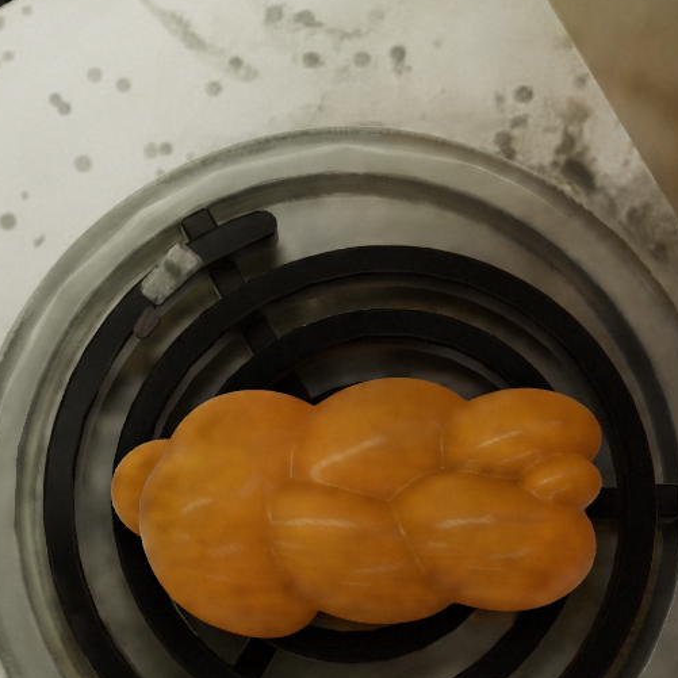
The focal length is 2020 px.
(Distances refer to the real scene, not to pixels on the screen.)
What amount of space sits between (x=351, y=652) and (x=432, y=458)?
36 millimetres

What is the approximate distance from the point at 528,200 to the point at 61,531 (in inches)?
3.88

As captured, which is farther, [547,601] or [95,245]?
[95,245]

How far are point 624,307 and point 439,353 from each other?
0.033 meters

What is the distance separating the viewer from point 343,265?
1.133 feet

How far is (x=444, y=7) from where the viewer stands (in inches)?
14.69

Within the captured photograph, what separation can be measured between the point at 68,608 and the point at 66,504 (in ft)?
0.057

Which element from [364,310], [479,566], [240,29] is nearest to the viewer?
[479,566]

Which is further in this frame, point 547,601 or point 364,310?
point 364,310

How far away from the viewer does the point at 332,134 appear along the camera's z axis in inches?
14.02

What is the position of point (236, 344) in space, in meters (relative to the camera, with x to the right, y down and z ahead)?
(-0.018, 0.001, 0.354)

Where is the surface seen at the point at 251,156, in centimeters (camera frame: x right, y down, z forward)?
(-1.5, -3.2, 35.5)

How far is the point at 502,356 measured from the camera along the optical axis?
0.342 meters

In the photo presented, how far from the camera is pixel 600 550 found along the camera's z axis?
0.348 metres

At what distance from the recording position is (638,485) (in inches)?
13.30

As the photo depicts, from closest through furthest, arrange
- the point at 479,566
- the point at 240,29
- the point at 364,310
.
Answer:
the point at 479,566 < the point at 364,310 < the point at 240,29

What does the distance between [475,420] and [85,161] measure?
0.093m

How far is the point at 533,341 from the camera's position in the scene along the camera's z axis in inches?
13.96

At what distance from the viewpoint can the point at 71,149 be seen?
36.8 centimetres

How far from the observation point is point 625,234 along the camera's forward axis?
36.5 cm

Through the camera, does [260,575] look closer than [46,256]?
Yes

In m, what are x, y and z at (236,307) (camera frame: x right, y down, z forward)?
(-0.017, -0.005, 0.343)

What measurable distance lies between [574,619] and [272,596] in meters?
0.059
